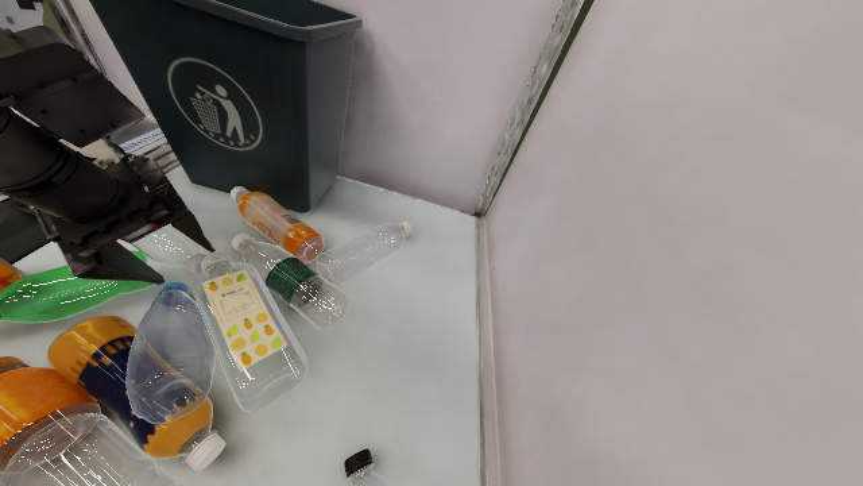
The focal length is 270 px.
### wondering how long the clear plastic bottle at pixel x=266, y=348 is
22.0 cm

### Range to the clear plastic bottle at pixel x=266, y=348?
31.7 cm

